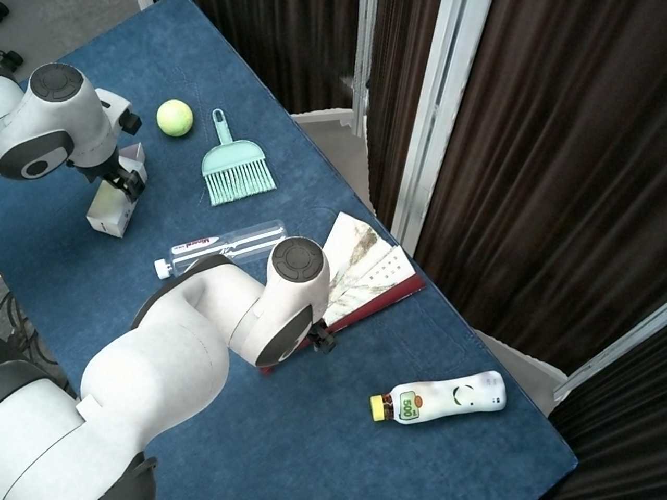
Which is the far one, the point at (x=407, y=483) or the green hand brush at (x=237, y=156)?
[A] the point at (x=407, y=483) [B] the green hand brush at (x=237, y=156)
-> B
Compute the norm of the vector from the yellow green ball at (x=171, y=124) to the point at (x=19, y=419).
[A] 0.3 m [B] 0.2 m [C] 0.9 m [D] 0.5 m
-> C
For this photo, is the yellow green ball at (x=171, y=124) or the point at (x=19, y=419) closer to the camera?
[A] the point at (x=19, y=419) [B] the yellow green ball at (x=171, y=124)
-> A
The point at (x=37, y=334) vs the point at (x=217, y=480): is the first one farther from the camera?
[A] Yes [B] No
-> A
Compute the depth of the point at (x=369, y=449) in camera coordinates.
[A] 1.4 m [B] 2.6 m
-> A
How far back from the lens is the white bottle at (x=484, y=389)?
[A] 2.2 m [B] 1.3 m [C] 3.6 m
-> B
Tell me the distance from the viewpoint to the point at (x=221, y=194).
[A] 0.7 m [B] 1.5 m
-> B
